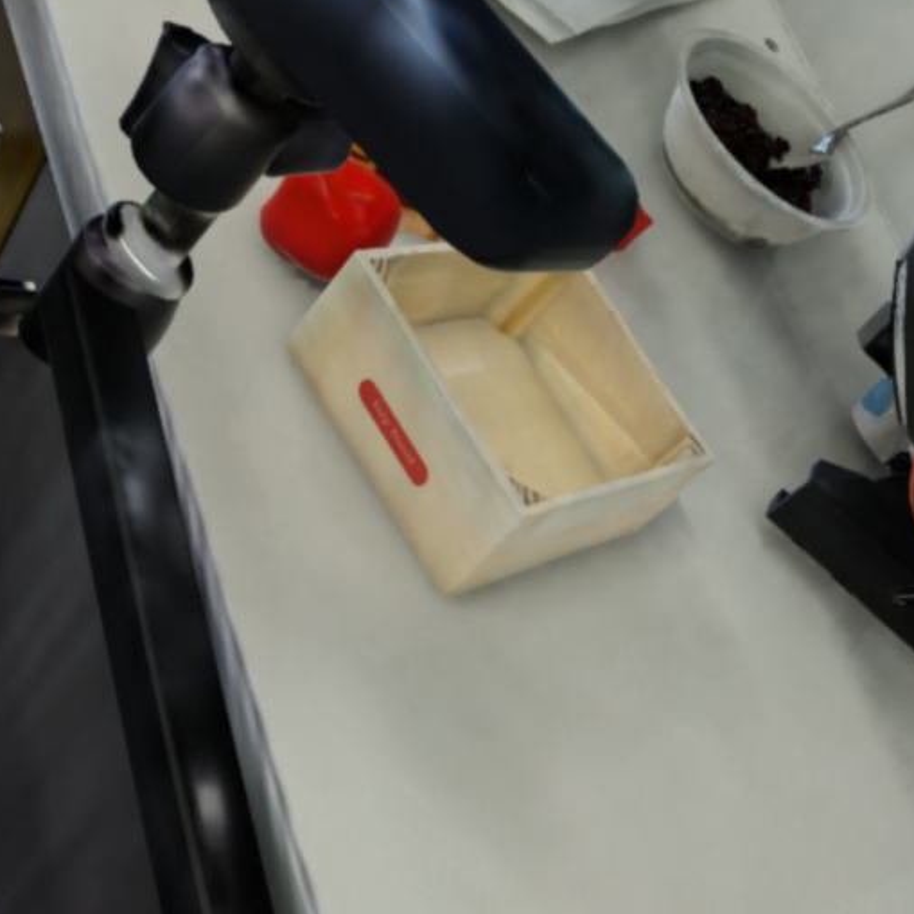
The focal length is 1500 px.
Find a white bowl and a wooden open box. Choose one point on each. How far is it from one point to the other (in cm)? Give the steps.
White bowl: pixel (758, 223), depth ≈ 90.3 cm
Wooden open box: pixel (598, 446), depth ≈ 73.0 cm
Gap in the image plane ≈ 17.6 cm
Depth gap = 90.3 - 73.0 = 17.3 cm
Distance = sqrt(gap in the image plane^2 + depth gap^2) = sqrt(17.6^2 + 17.3^2) = 24.7 cm
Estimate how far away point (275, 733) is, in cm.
55.2
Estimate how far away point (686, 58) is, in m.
0.894
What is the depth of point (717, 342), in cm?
86.6
